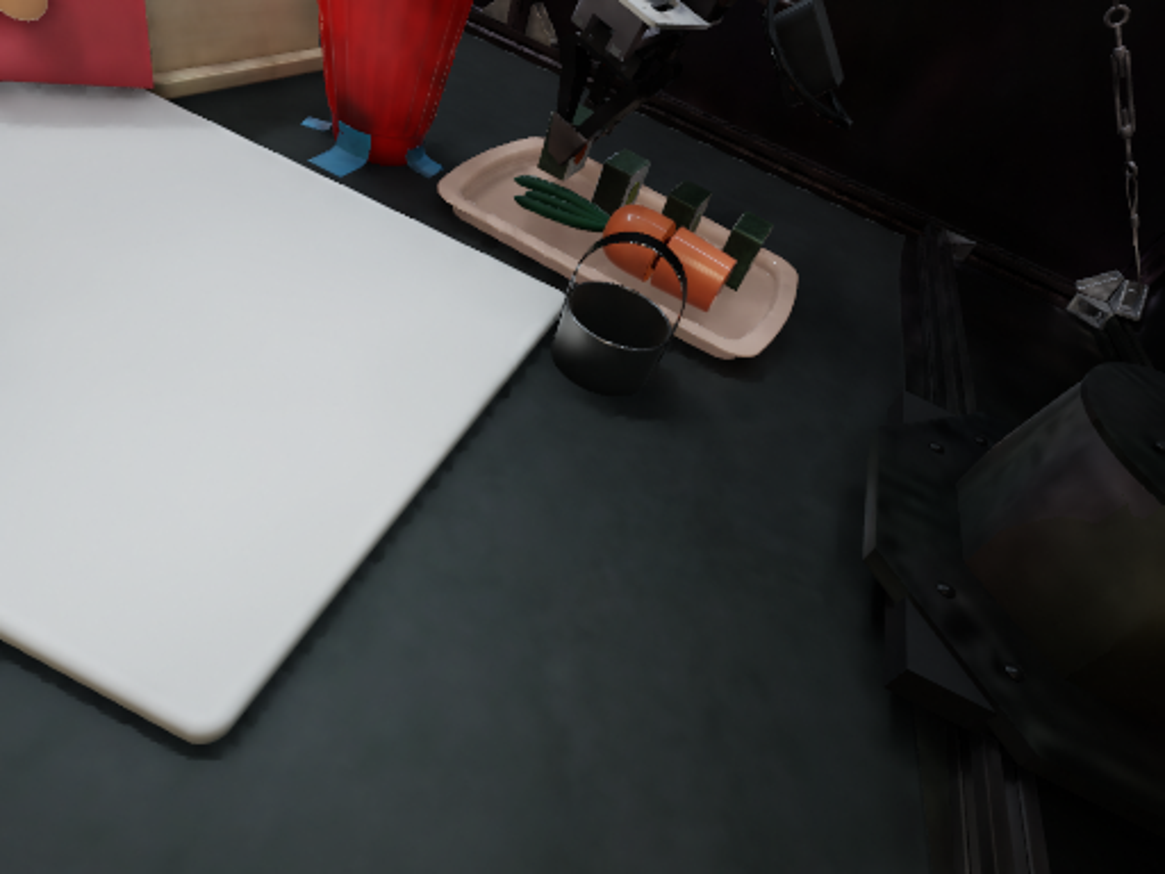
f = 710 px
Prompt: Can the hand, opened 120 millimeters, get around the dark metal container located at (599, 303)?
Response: yes

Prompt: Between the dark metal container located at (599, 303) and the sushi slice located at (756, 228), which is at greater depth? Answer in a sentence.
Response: Between the dark metal container located at (599, 303) and the sushi slice located at (756, 228), the greater distance from the camera belongs to the sushi slice.

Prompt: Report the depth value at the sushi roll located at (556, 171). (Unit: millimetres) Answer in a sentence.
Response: From the lens, the sushi roll located at (556, 171) is about 473 millimeters away.

